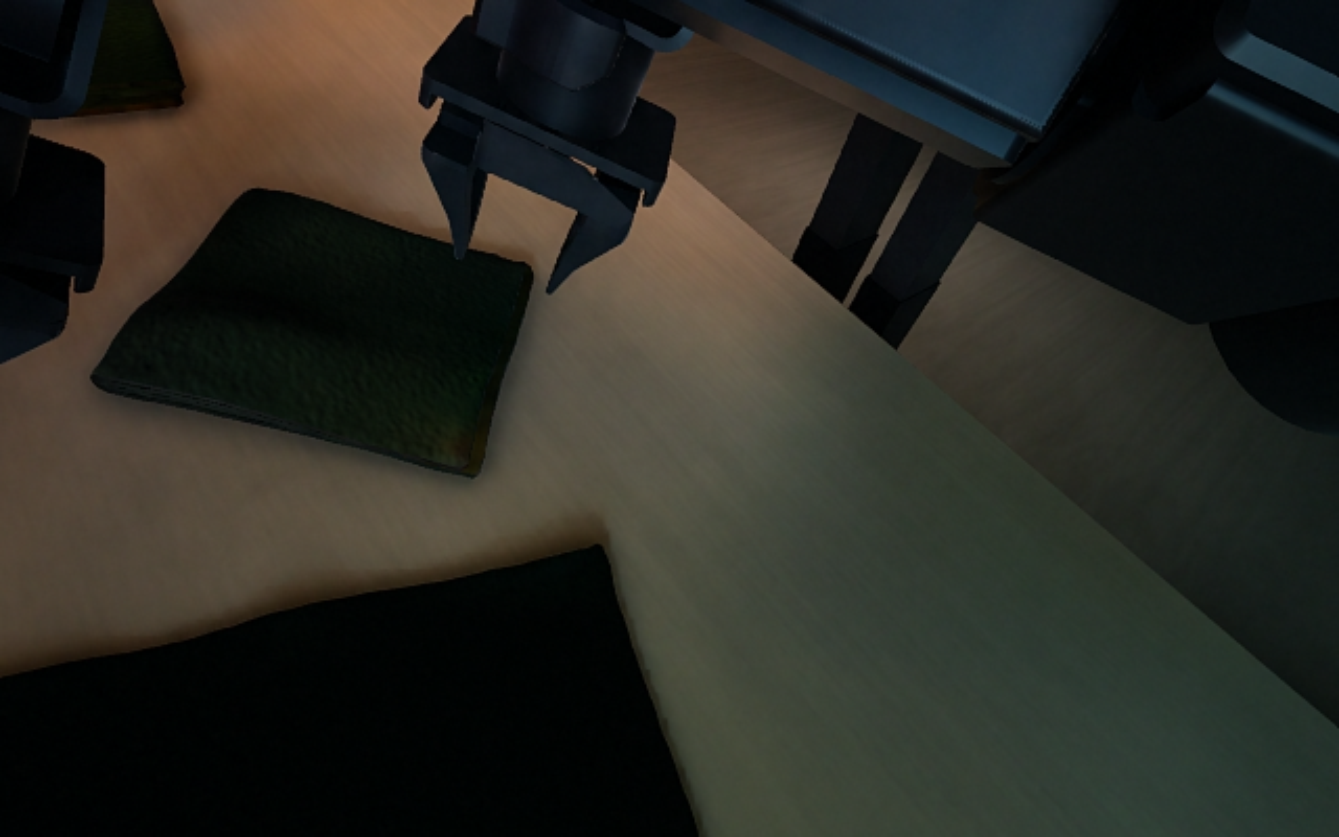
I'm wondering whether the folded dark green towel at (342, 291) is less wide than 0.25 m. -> Yes
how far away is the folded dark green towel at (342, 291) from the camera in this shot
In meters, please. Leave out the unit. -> 0.354
